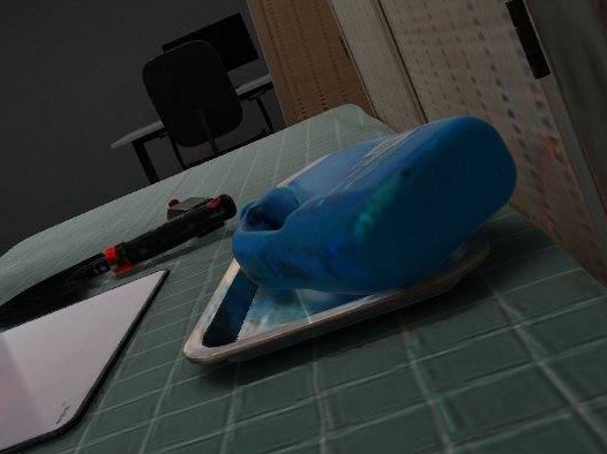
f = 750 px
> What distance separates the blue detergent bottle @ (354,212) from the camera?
About 16.0 inches
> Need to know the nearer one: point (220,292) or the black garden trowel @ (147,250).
Point (220,292)
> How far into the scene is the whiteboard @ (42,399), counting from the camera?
About 20.1 inches
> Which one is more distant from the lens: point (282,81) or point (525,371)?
Point (282,81)
